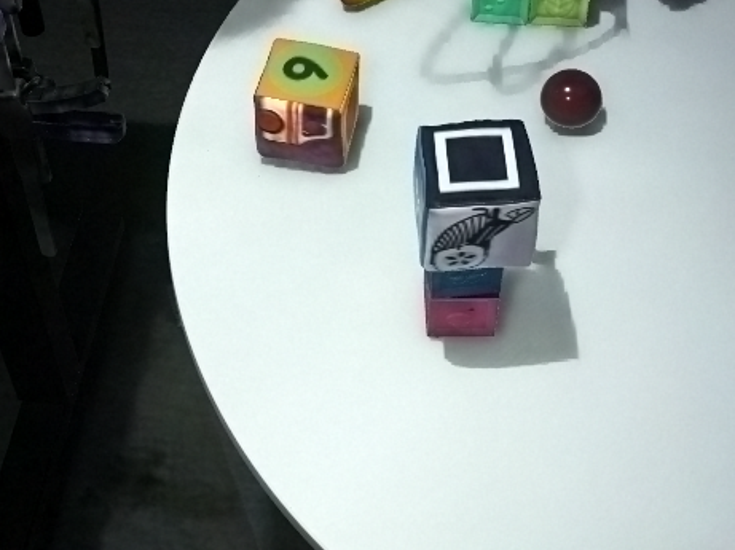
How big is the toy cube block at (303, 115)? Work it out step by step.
Real size ~ 10.6 cm
Edges: (296, 162), (315, 43)
Size in pixels = sqrt((315 - 296)**2 + (162 - 43)**2) = 121 px
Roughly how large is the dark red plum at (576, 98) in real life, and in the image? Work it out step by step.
Real size ~ 5.3 cm
Edges: (540, 98), (602, 98)
Size in pixels = 602 - 540 = 62 px
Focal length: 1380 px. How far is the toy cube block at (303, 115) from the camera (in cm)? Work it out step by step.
Distance from the camera = focal length * real size / size in pixels = 1380 * 10.6 / 121 = 120.9 cm
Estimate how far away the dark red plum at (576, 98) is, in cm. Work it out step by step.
Distance from the camera = focal length * real size / size in pixels = 1380 * 5.3 / 62 = 118.0 cm
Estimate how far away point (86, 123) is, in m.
1.201
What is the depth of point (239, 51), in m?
1.325
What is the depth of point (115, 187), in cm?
216.5
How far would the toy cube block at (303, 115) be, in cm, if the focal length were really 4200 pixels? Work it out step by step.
Distance from the camera = focal length * real size / size in pixels = 4200 * 10.6 / 121 = 367.9 cm
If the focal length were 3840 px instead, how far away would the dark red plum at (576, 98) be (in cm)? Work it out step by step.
Distance from the camera = focal length * real size / size in pixels = 3840 * 5.3 / 62 = 328.3 cm
